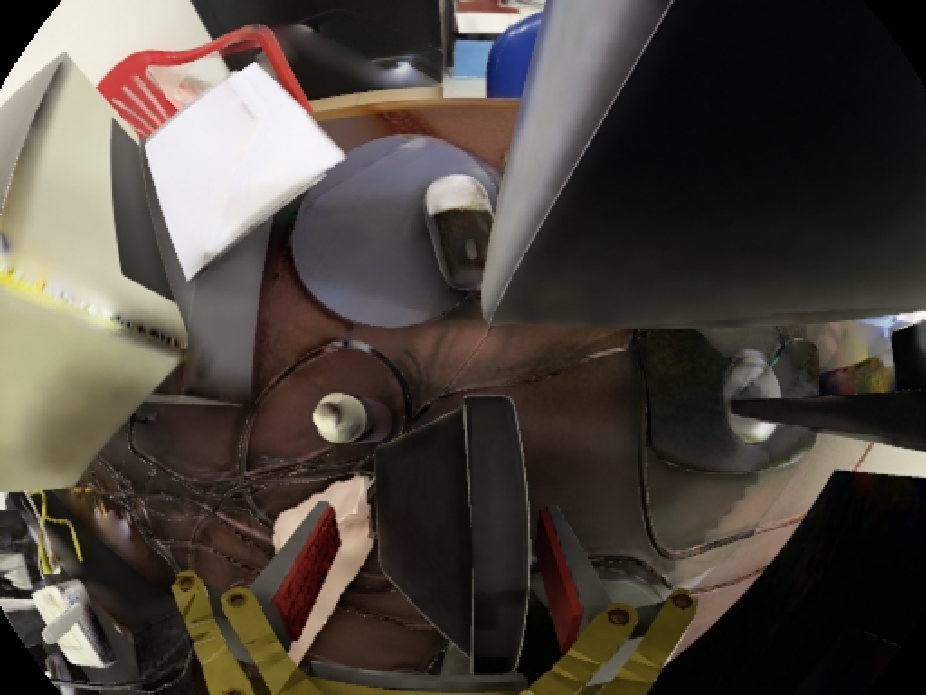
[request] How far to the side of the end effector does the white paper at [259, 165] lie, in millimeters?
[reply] 149 millimeters to the left
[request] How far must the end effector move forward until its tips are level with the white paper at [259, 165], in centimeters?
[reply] 11.8 centimeters
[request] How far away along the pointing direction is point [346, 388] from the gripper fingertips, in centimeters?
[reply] 16.6 centimeters
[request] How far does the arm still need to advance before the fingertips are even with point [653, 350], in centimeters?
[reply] 16.6 centimeters
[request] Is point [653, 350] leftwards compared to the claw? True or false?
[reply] false
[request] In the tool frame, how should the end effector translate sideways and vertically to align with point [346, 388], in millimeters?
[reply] 92 millimeters to the left / 11 millimeters up
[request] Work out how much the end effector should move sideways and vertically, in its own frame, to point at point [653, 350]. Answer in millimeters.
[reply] 185 millimeters to the right / 44 millimeters up
